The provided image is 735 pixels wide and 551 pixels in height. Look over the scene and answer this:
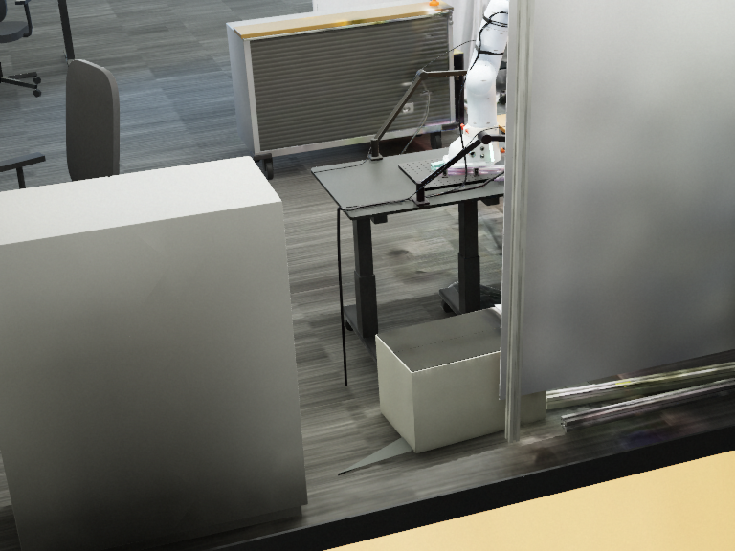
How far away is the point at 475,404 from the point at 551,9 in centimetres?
141.6

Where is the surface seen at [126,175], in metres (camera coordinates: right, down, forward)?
(-0.748, -0.311, 3.758)

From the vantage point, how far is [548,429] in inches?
170.74

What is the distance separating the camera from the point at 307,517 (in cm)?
394.5

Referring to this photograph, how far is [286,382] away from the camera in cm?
373.0

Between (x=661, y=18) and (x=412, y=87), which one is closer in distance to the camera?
(x=661, y=18)

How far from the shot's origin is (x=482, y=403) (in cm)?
426.8

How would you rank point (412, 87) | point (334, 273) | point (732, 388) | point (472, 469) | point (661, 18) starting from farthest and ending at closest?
point (334, 273) → point (412, 87) → point (732, 388) → point (472, 469) → point (661, 18)

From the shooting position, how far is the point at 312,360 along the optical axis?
4.908m

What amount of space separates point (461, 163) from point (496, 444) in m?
1.096

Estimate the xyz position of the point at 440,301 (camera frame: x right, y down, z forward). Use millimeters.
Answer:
(323, 116, 5326)

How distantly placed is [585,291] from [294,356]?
107.4 cm

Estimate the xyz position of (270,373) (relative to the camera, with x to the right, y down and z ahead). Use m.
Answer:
(-0.297, 0.300, 3.701)

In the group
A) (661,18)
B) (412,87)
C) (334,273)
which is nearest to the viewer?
(661,18)

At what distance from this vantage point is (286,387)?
3.738 m

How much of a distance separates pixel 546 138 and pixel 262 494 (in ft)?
4.750

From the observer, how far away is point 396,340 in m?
4.323

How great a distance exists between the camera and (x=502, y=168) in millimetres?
4624

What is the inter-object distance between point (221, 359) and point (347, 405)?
103.6 cm

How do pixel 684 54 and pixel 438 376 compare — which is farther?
pixel 438 376

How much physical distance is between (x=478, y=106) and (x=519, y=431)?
1234 mm

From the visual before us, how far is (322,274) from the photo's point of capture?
566.2cm

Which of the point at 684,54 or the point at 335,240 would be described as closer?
the point at 684,54
